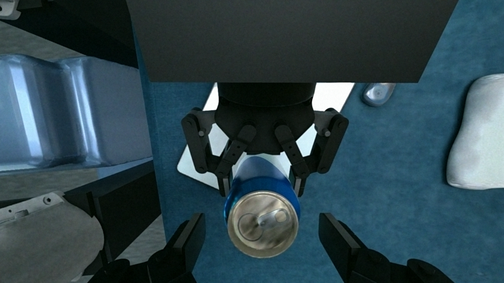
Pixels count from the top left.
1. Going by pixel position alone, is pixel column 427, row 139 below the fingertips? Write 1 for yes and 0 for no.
0.
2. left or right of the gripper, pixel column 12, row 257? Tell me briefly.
Left, I think.
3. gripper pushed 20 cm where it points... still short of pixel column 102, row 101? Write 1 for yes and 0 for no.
1
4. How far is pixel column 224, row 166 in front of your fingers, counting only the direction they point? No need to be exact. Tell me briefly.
Looks like 3 cm.
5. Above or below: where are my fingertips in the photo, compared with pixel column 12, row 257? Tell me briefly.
The fingertips appear above pixel column 12, row 257 in the photo.
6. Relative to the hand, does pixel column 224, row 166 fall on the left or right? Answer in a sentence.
That's left.
